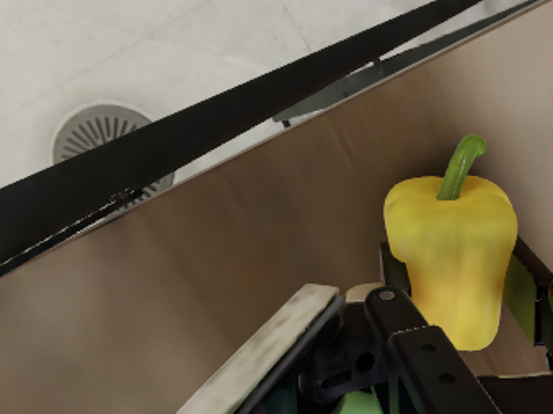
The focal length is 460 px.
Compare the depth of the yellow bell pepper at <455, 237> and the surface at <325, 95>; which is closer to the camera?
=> yellow bell pepper at <455, 237>
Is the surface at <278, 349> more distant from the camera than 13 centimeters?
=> no
